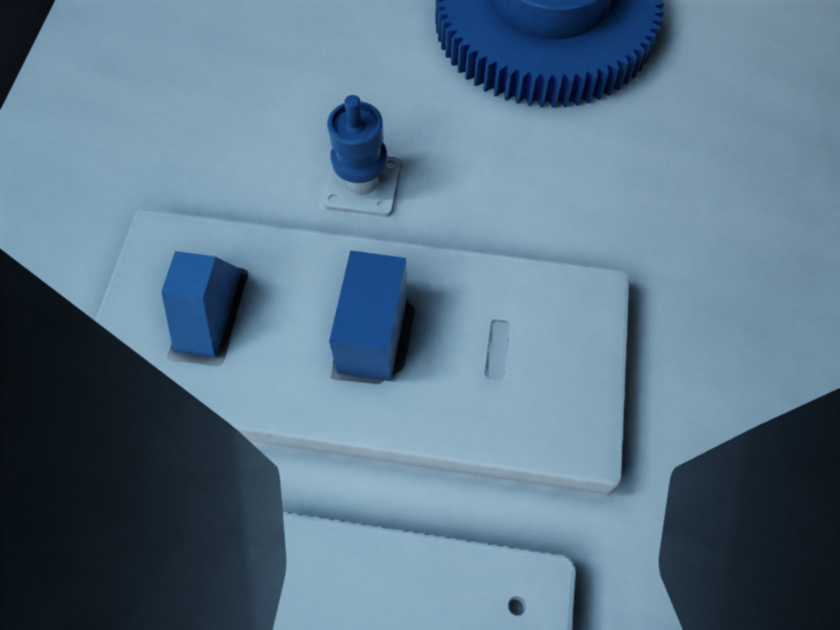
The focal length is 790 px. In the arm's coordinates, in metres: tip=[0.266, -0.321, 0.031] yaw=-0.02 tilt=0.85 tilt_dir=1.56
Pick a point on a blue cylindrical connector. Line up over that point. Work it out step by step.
Blue cylindrical connector: at (358, 151)
Where the gripper would land: (448, 608)
Offset right in the image ~ -0.019 m
Offset up in the image ~ 0.096 m
Image right, in the arm's axes = (cos(yaw), sin(yaw)) = (cos(-0.02), sin(-0.02)) = (1.000, -0.020)
Image up, in the arm's axes = (-sin(yaw), cos(yaw)) = (0.020, 1.000)
Move = offset right * image right + offset up * image up = -0.019 * (1.000, -0.020) + 0.096 * (0.020, 1.000) = (-0.017, 0.096) m
Goal = tip + move = (0.266, -0.321) + (-0.017, 0.096) = (0.249, -0.225) m
Distance to move = sqrt((-0.017)**2 + 0.096**2) = 0.097 m
Lined up before the move (within 0.02 m)? 0.097 >= 0.02, so no
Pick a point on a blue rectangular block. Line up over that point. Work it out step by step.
Blue rectangular block: at (358, 309)
Where the gripper would land: (448, 608)
Offset right in the image ~ -0.017 m
Offset up in the image ~ 0.054 m
Image right, in the arm's axes = (cos(yaw), sin(yaw)) = (cos(-0.02), sin(-0.02)) = (1.000, -0.020)
Image up, in the arm's axes = (-sin(yaw), cos(yaw)) = (0.020, 1.000)
Move = offset right * image right + offset up * image up = -0.017 * (1.000, -0.020) + 0.054 * (0.020, 1.000) = (-0.016, 0.054) m
Goal = tip + move = (0.266, -0.321) + (-0.016, 0.054) = (0.250, -0.267) m
Distance to move = sqrt((-0.016)**2 + 0.054**2) = 0.056 m
Lined up before the move (within 0.02 m)? 0.056 >= 0.02, so no
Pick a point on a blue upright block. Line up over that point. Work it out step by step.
Blue upright block: at (211, 288)
Where the gripper would land: (448, 608)
Offset right in the image ~ -0.048 m
Offset up in the image ~ 0.059 m
Image right, in the arm's axes = (cos(yaw), sin(yaw)) = (cos(-0.02), sin(-0.02)) = (1.000, -0.020)
Image up, in the arm's axes = (-sin(yaw), cos(yaw)) = (0.020, 1.000)
Move = offset right * image right + offset up * image up = -0.048 * (1.000, -0.020) + 0.059 * (0.020, 1.000) = (-0.047, 0.060) m
Goal = tip + move = (0.266, -0.321) + (-0.047, 0.060) = (0.219, -0.261) m
Distance to move = sqrt((-0.047)**2 + 0.060**2) = 0.076 m
Lined up before the move (within 0.02 m)? 0.076 >= 0.02, so no
